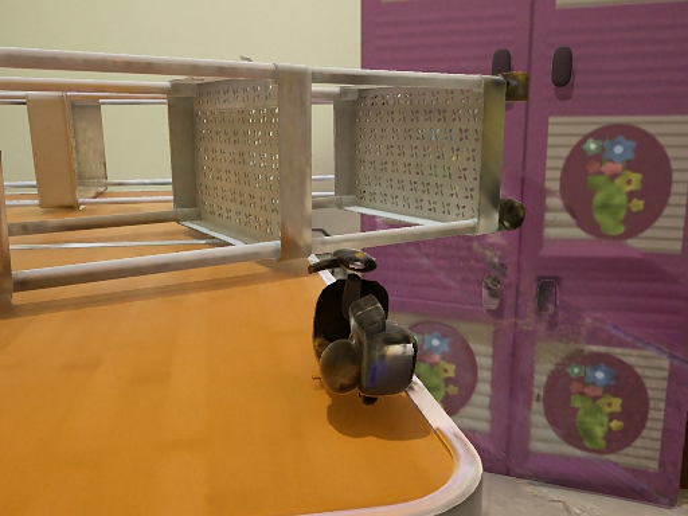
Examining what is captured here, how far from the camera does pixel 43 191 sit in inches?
39.83

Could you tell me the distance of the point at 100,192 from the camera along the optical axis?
1268 millimetres

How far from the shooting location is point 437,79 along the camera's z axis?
0.67 m

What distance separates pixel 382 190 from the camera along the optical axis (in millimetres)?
938

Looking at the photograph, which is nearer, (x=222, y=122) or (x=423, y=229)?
(x=423, y=229)

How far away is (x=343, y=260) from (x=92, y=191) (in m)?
1.08

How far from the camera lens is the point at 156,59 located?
1.669 feet

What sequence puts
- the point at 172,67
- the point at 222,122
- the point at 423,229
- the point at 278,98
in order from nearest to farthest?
the point at 172,67, the point at 278,98, the point at 423,229, the point at 222,122

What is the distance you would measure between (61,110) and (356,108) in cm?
47.1

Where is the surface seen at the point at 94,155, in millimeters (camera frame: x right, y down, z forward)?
(-529, -218, 1317)

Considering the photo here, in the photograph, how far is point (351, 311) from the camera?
30.3 cm

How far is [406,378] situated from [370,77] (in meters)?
0.42

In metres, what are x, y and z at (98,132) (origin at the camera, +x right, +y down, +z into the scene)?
(-0.518, -0.265, 1.310)

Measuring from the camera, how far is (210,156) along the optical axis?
0.81 meters

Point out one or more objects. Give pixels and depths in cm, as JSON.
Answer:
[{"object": "white shelf rack", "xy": [70, 160], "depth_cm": 100.7}, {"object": "black toy motorbike", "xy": [337, 336], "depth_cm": 34.6}]

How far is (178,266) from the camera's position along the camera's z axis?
21.54 inches

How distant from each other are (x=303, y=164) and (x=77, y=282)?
227 mm

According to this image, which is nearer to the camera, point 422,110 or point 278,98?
point 278,98
